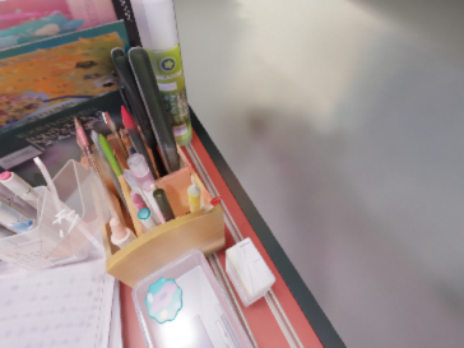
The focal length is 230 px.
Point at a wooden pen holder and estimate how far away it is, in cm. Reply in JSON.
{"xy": [176, 203], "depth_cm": 31.6}
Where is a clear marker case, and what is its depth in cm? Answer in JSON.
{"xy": [46, 216], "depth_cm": 24.1}
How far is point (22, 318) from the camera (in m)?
0.257
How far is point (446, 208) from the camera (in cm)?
116.1
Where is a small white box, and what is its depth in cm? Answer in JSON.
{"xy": [253, 279], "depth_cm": 22.1}
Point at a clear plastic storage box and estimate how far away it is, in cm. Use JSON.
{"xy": [189, 319], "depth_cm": 22.4}
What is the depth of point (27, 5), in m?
0.176
